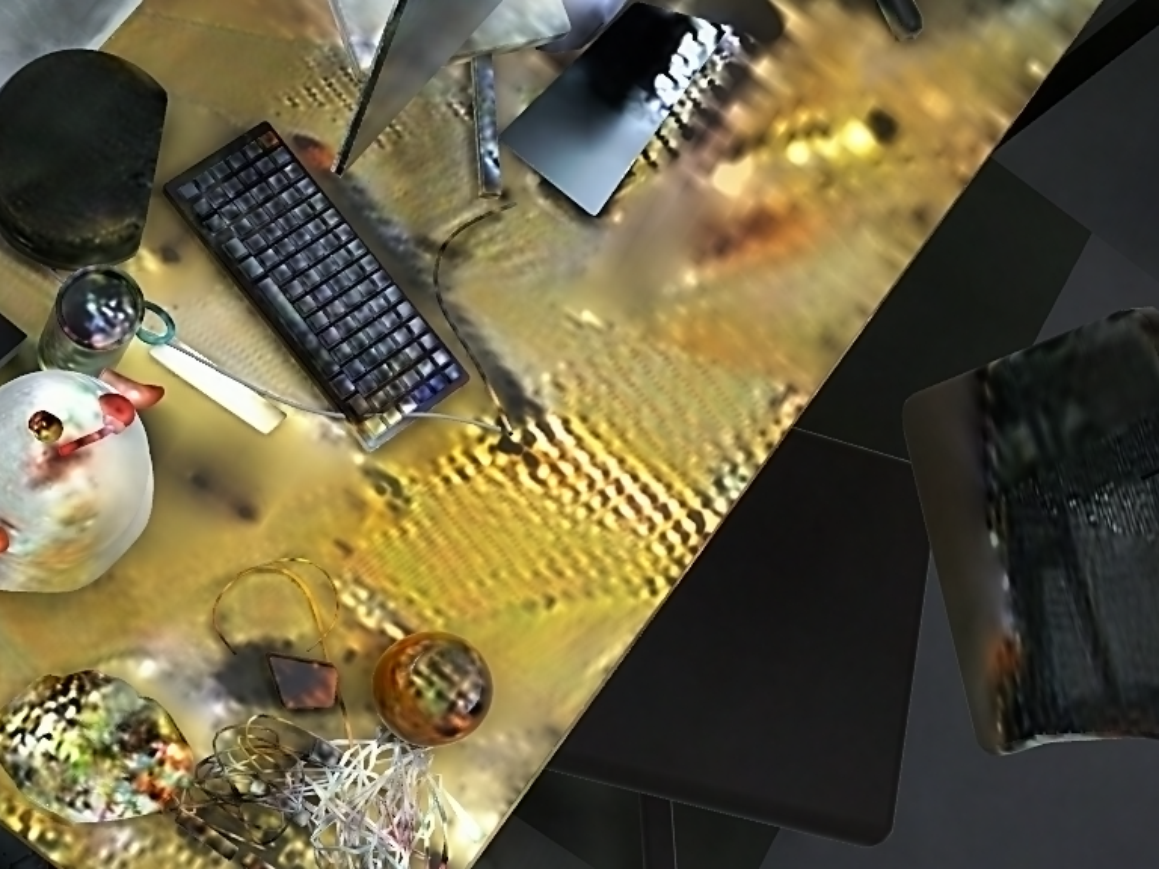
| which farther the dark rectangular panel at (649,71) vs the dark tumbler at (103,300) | the dark rectangular panel |
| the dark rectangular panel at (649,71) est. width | 0.4 ft |
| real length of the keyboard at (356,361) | 1.0 ft |
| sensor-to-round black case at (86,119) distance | 7.7 ft |
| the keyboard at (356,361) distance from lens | 8.0 ft |
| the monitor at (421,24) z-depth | 7.2 ft |
